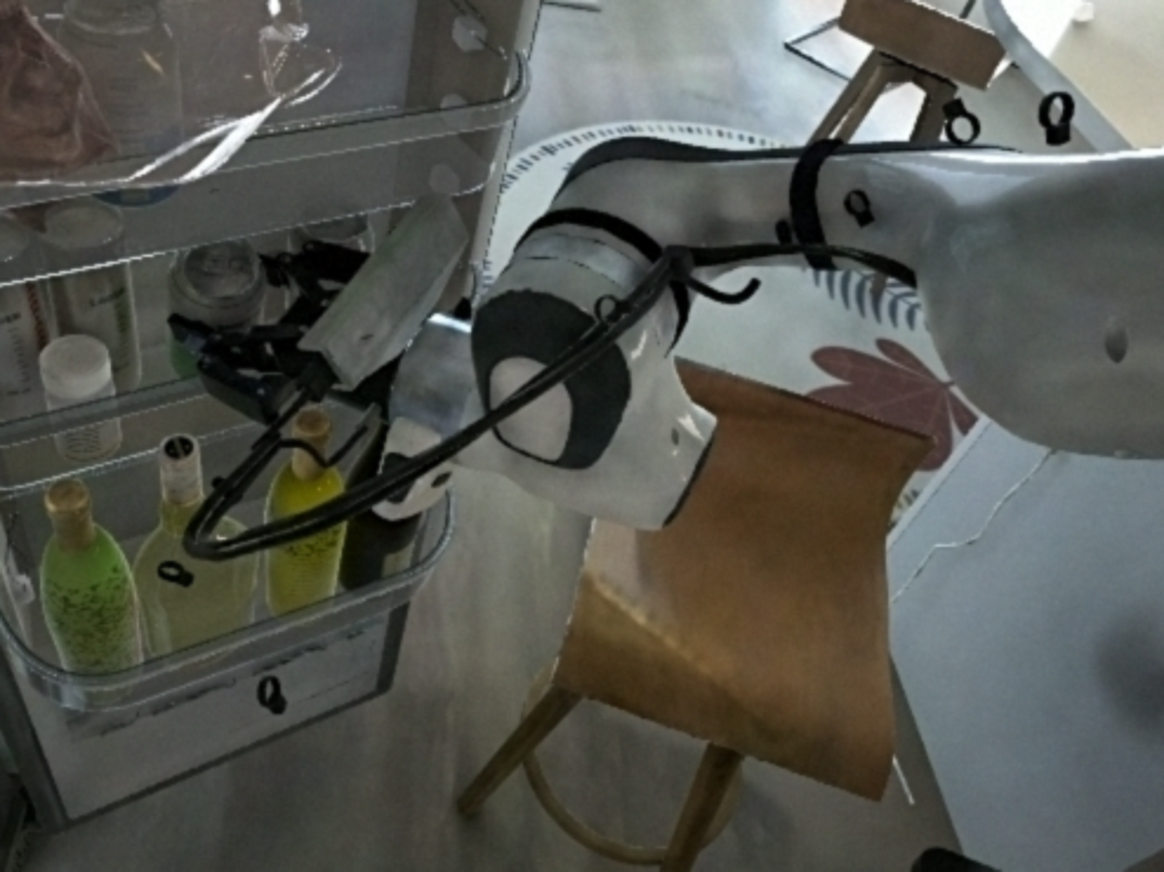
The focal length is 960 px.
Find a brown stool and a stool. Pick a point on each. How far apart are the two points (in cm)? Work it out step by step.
Brown stool: pixel (795, 583), depth ≈ 109.2 cm
Stool: pixel (941, 41), depth ≈ 203.7 cm
Offset in the image plane ≈ 112.9 cm
Depth offset = 203.7 - 109.2 = 94.5 cm
Total distance = √(offset in the image plane² + depth offset²) = √(112.9² + 94.5²) = 147.2 cm
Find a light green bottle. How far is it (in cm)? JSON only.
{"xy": [76, 552], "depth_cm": 68.7}
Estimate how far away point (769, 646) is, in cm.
102.6
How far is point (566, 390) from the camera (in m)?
0.459
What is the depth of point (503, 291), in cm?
46.9
